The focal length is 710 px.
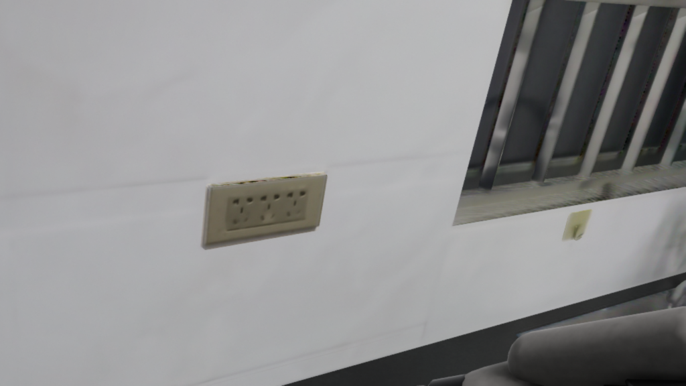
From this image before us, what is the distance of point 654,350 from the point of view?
298mm

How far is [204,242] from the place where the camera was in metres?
0.817

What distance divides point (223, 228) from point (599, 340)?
1.852ft

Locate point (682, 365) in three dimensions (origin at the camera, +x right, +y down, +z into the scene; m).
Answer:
(0.139, 0.071, 0.290)

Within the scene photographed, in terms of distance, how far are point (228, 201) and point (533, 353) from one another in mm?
520

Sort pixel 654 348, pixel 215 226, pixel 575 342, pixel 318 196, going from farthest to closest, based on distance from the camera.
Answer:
pixel 318 196, pixel 215 226, pixel 575 342, pixel 654 348

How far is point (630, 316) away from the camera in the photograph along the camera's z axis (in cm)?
32.1

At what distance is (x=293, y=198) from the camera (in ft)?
2.814

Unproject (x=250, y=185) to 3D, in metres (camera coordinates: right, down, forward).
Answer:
(-0.107, -0.009, 0.815)

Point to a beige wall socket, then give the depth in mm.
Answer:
[230, 207], 814 mm

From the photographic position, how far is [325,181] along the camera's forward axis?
87.3 centimetres

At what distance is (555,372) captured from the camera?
1.098ft

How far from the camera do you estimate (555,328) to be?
350 mm

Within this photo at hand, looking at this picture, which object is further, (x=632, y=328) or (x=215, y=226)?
(x=215, y=226)

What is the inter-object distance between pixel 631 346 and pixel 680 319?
24 millimetres

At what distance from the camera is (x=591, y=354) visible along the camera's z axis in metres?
0.320

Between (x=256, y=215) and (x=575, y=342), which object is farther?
(x=256, y=215)

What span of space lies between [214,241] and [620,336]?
1.902 ft
